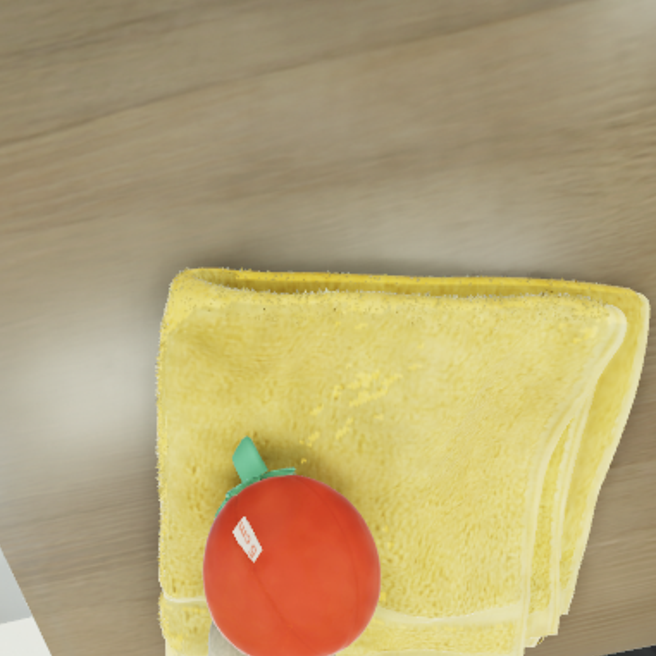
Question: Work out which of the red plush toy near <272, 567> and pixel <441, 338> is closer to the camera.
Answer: the red plush toy near <272, 567>

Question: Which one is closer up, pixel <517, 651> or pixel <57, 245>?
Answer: pixel <57, 245>

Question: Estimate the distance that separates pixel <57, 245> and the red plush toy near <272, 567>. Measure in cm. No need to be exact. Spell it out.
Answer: twelve centimetres

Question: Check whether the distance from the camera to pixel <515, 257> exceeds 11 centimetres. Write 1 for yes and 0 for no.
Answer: 1

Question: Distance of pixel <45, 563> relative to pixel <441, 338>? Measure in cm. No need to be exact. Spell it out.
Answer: nineteen centimetres

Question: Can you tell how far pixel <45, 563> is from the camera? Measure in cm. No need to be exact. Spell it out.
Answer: nineteen centimetres

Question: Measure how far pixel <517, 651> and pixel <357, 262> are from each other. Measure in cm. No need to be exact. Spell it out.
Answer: eighteen centimetres

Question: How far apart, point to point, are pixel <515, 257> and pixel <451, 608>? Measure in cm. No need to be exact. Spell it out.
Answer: thirteen centimetres

